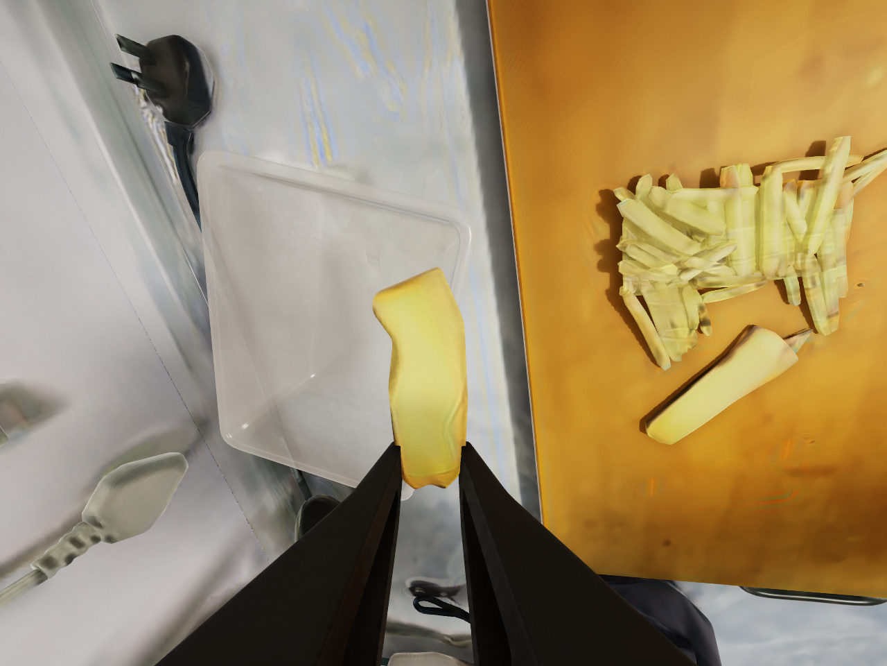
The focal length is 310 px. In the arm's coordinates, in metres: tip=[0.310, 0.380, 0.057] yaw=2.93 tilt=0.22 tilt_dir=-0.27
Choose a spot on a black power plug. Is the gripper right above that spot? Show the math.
Black power plug: at (167, 87)
Where the gripper would land: (469, 335)
Offset right in the image: about -0.175 m
Offset up in the image: about 0.138 m
Image right, in the arm's axes = (cos(yaw), sin(yaw)) = (cos(2.93), sin(2.93)) = (-0.978, 0.210)
Image up, in the arm's axes = (-sin(yaw), cos(yaw)) = (-0.210, -0.978)
Move = offset right * image right + offset up * image up = -0.175 * (-0.978, 0.210) + 0.138 * (-0.210, -0.978) = (0.142, -0.172) m
Target = tip + move = (0.310, 0.380) + (0.142, -0.172) = (0.452, 0.208) m
Distance to move = sqrt(0.142^2 + (-0.172)^2) = 0.223 m
Lined up (within 0.02 m)? 0.223 >= 0.02, so no
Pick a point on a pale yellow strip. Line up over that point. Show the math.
Pale yellow strip: at (739, 262)
Where the gripper would land: (469, 335)
Offset right in the image: about 0.120 m
Offset up in the image: about 0.061 m
Image right, in the arm's axes = (cos(yaw), sin(yaw)) = (cos(2.93), sin(2.93)) = (-0.978, 0.210)
Image up, in the arm's axes = (-sin(yaw), cos(yaw)) = (-0.210, -0.978)
Move = offset right * image right + offset up * image up = 0.120 * (-0.978, 0.210) + 0.061 * (-0.210, -0.978) = (-0.130, -0.034) m
Target = tip + move = (0.310, 0.380) + (-0.130, -0.034) = (0.180, 0.346) m
Distance to move = sqrt((-0.130)^2 + (-0.034)^2) = 0.134 m
Already lined up (within 0.02 m)? 0.134 >= 0.02, so no
